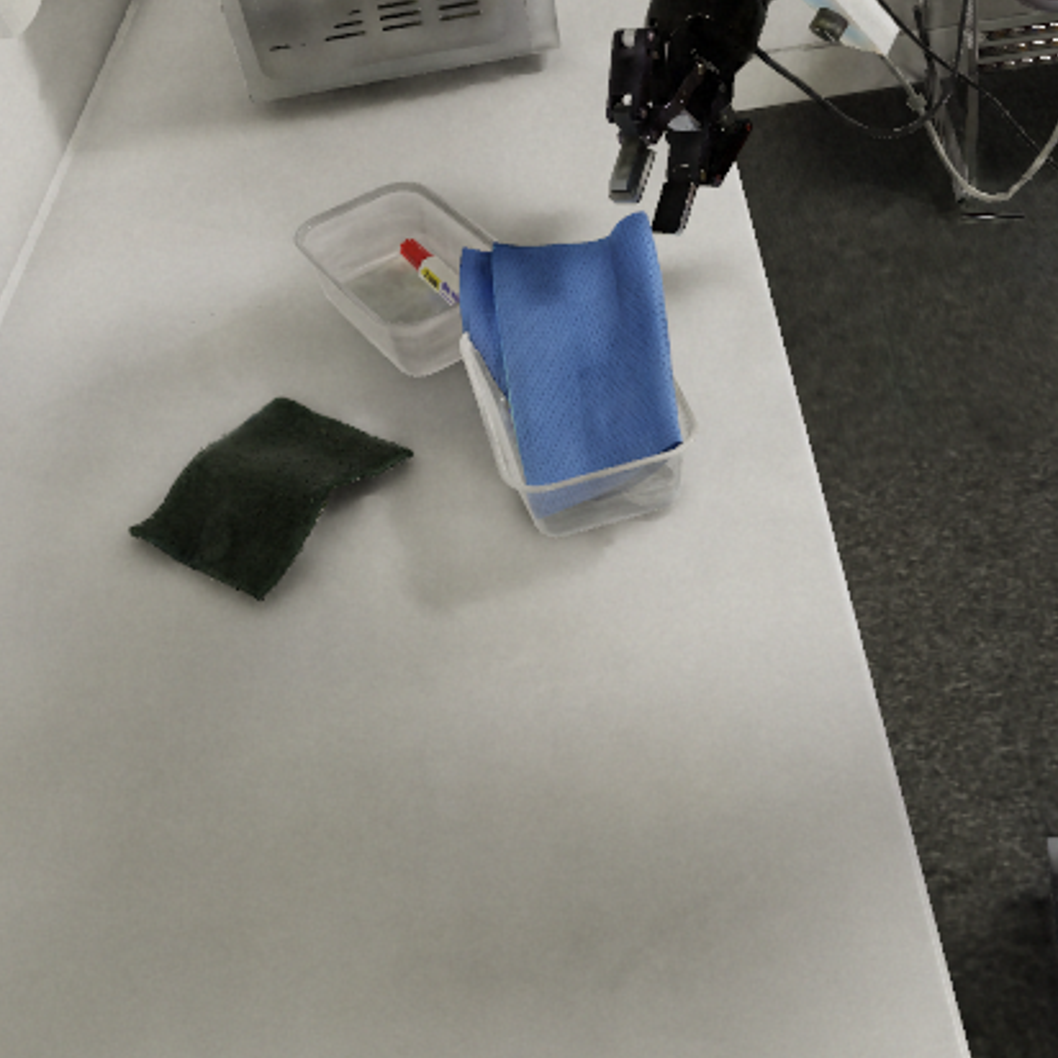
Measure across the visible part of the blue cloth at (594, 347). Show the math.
True size ≈ 11.7 cm
Edges: (488, 369), (667, 332)
Apparent size = √((667 - 488)² + (369 - 332)²) = 183 px
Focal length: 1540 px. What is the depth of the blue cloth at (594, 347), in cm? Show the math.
Depth = focal length · true size / apparent size = 1540 · 11.7 / 183 = 98.5 cm
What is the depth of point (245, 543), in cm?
90.8
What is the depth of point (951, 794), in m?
1.744
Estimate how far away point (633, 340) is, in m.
0.933
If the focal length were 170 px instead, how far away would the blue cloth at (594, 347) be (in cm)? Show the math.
Depth = focal length · true size / apparent size = 170 · 11.7 / 183 = 10.9 cm
